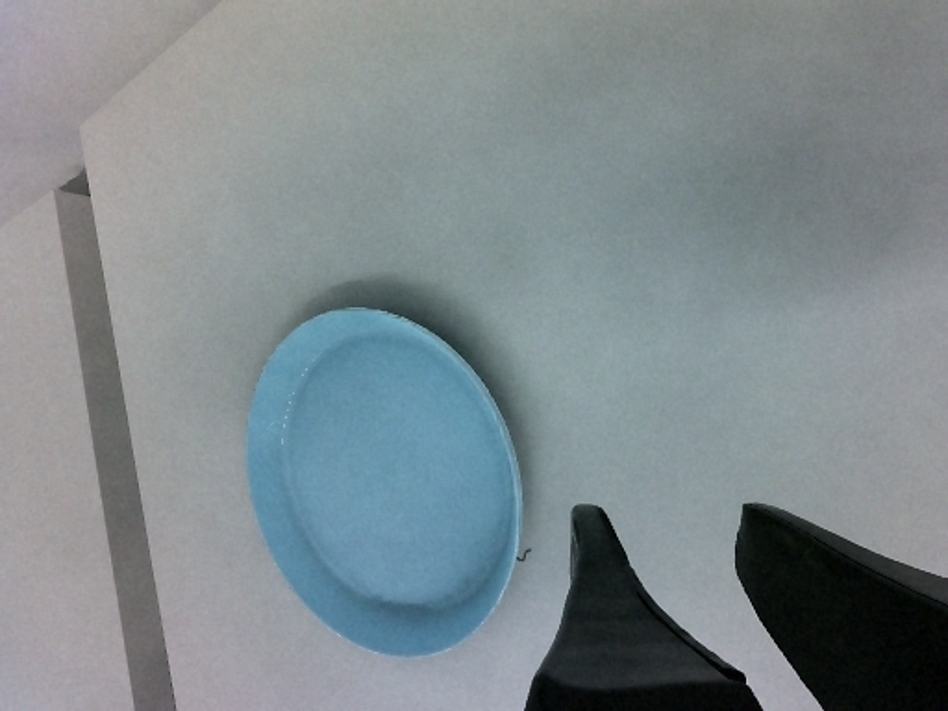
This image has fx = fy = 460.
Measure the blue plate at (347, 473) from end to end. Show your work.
Actual size ≈ 18.5 cm
Edge pixels: (327, 312), (441, 653)
Size in the image = √((441 − 327)² + (653 − 312)²) = 360 px
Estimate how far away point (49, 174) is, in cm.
46.4
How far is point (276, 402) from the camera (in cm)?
28.8
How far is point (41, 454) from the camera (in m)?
0.477
